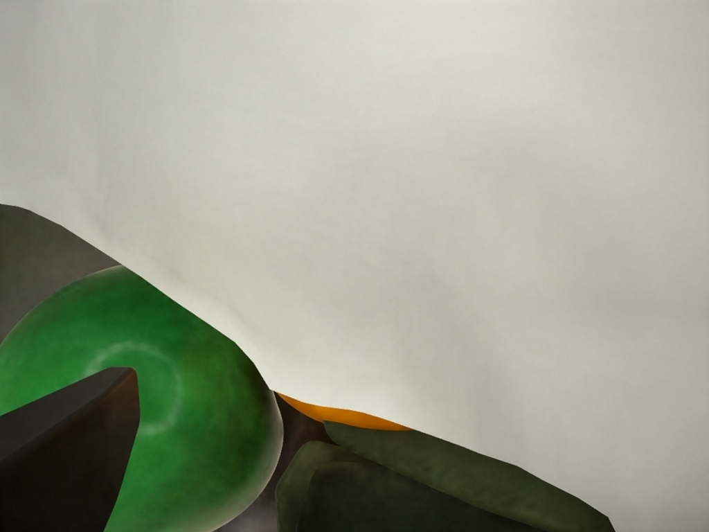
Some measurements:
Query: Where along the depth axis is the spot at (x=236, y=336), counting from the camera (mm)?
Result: It's about 102 mm away.
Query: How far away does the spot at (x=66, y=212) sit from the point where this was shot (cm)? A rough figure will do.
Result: Roughly 10 cm from the viewpoint.
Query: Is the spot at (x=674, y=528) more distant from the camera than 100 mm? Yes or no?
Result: No
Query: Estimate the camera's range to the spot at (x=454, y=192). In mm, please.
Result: 78 mm from the camera.
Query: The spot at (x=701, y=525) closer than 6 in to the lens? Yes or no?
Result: Yes
